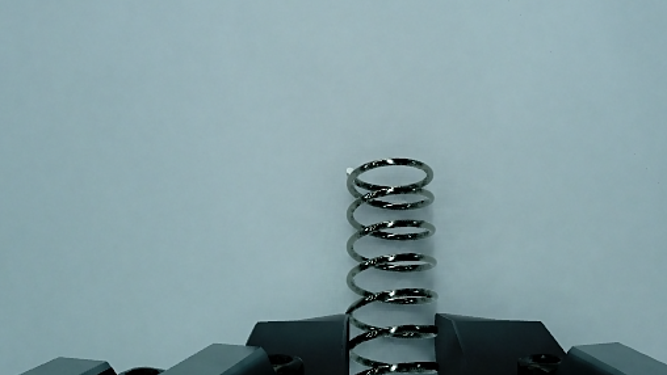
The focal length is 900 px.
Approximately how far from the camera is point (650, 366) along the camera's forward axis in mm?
74

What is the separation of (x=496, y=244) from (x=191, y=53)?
0.241 feet

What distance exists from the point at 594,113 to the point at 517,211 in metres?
0.027

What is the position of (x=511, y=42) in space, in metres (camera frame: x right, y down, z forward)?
(0.037, -0.030, 0.185)

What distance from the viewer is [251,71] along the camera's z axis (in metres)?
0.184

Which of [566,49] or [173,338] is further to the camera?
[566,49]

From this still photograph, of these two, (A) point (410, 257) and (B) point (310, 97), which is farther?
(B) point (310, 97)

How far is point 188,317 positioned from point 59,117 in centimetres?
5.0

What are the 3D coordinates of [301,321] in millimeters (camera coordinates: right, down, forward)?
(-4, 18, 125)

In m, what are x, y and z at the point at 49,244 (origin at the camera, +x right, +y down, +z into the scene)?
(-0.053, 0.011, 0.172)

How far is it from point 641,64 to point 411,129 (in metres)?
0.050

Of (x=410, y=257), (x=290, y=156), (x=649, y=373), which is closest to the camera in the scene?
(x=649, y=373)

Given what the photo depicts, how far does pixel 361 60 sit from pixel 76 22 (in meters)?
0.060

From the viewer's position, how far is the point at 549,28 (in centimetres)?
18.6

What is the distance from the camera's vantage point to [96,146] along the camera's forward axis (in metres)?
0.179

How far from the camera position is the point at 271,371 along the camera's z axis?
0.083 metres

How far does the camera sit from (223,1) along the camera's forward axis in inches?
7.52

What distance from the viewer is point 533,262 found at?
16.7 centimetres

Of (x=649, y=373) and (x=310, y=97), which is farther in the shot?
(x=310, y=97)

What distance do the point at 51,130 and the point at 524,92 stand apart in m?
0.094

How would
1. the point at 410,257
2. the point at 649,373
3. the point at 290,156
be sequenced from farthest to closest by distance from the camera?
1. the point at 290,156
2. the point at 410,257
3. the point at 649,373

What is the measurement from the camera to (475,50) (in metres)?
0.185

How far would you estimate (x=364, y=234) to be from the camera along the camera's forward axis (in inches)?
6.09
